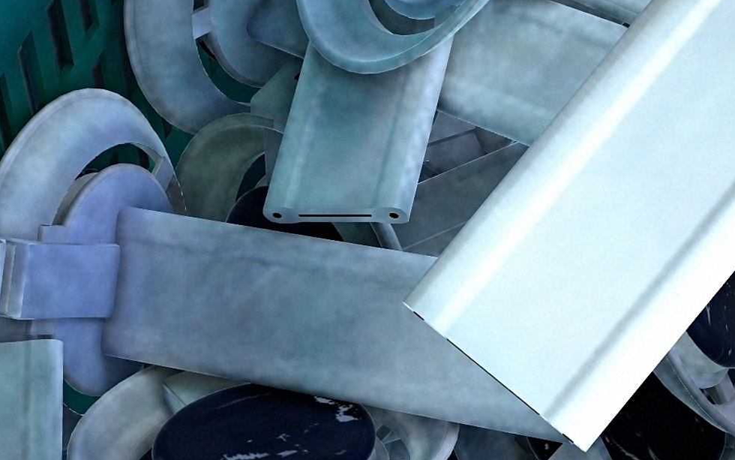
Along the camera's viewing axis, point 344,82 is 102.2 cm out.
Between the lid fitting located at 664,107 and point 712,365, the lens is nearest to the lid fitting located at 664,107.
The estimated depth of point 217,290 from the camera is 101.7 cm.
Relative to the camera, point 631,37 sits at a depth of 66.1 cm.
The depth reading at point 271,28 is 106.6 cm.
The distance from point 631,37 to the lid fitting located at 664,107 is 1.8 cm.
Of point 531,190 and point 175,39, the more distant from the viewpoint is point 175,39.
